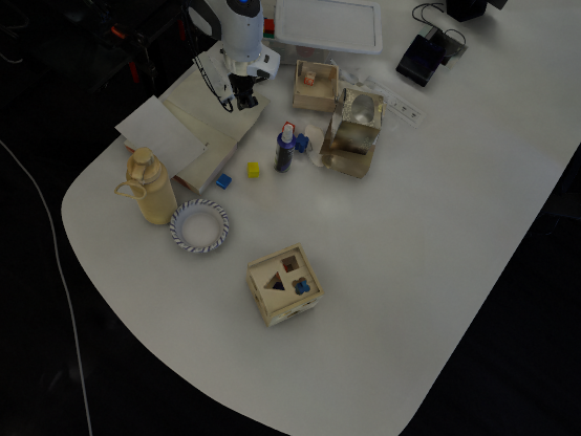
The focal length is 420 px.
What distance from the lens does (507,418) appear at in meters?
1.752

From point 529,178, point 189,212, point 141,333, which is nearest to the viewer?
point 141,333

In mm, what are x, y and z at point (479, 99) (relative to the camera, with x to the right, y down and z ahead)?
(651, -406, 1454)

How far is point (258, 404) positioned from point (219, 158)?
0.655 meters

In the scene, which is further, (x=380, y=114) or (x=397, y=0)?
(x=397, y=0)

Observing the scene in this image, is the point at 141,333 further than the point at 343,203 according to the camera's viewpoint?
No

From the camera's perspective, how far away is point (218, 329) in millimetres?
1043

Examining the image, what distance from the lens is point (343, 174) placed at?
1268 millimetres

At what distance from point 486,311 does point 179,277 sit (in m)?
1.514

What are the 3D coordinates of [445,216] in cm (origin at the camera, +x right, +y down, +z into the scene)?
(46.6, -0.3, 125.3)

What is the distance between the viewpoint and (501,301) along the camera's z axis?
1971 millimetres

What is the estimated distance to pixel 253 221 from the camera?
1.172 m

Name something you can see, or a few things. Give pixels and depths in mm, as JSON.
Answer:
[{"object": "white paper", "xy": [153, 122], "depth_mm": 1201}, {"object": "round white dish", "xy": [198, 233], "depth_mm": 1139}, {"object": "small wooden box", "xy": [323, 82], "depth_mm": 1393}, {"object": "grey box", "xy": [346, 128], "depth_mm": 1147}, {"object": "white bin lid", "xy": [314, 29], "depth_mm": 1324}]

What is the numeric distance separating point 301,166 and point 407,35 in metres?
0.680

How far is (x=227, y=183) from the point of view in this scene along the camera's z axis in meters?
1.191

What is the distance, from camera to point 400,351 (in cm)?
107.3

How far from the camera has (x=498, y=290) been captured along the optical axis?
6.533ft

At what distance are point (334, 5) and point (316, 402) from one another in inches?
46.55
